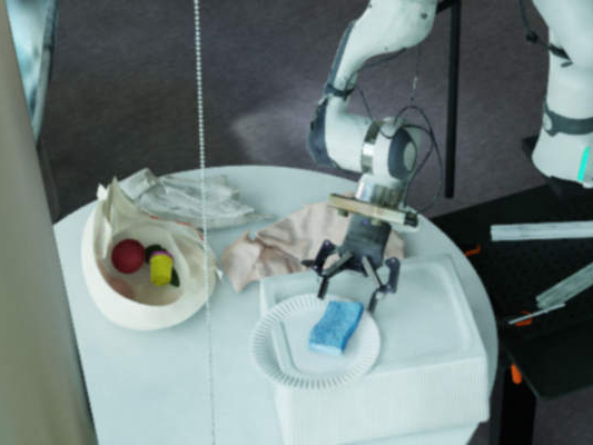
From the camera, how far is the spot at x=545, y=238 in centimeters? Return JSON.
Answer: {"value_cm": 284}
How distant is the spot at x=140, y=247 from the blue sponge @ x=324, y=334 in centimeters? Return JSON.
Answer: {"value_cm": 52}
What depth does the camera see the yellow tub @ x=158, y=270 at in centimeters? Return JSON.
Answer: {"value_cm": 258}
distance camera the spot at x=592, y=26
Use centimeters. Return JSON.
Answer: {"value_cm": 227}
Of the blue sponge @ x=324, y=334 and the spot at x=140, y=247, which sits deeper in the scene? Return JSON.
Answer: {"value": "spot at x=140, y=247"}
